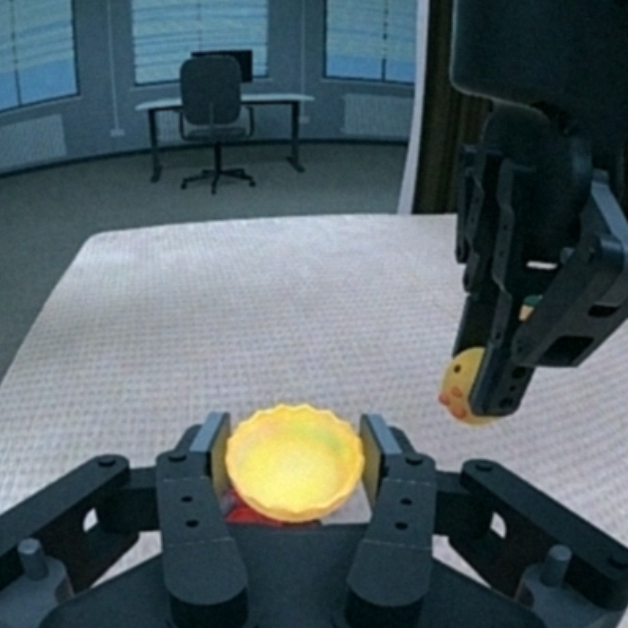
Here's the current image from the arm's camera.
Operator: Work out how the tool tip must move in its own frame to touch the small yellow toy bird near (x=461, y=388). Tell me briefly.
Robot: The move is 2.9 inches to the right, 0.4 inches up and 1.3 inches forward.
